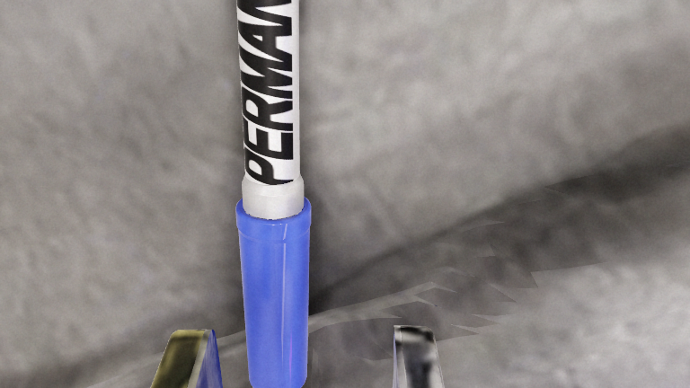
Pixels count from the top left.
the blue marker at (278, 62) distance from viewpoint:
104mm
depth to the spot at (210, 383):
105mm
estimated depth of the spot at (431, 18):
108mm
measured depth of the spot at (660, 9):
113mm
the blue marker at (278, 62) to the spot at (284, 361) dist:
66mm
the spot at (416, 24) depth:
109mm
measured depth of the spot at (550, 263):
121mm
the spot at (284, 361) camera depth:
132mm
